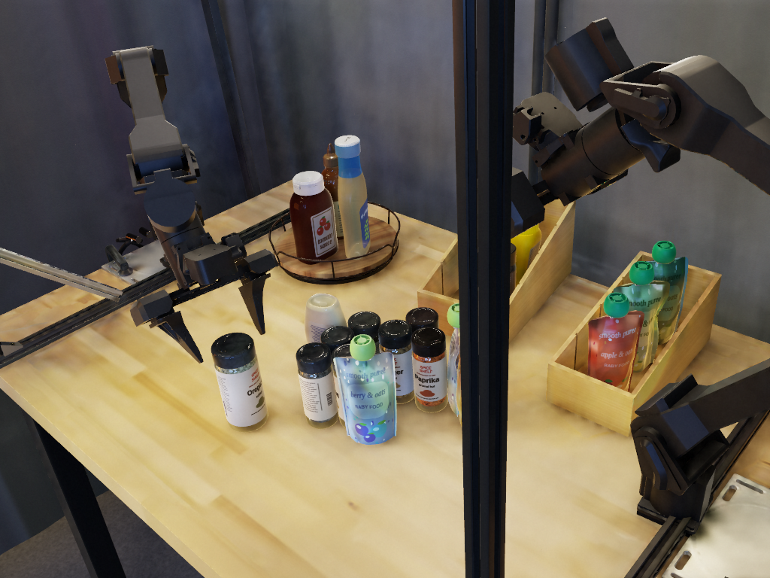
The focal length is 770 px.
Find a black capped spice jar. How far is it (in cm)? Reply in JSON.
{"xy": [438, 394], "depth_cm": 102.1}
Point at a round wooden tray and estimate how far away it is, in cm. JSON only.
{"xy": [284, 250], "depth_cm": 139.8}
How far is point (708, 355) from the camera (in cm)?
110.1
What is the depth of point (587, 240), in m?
1.52
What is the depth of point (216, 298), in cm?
132.6
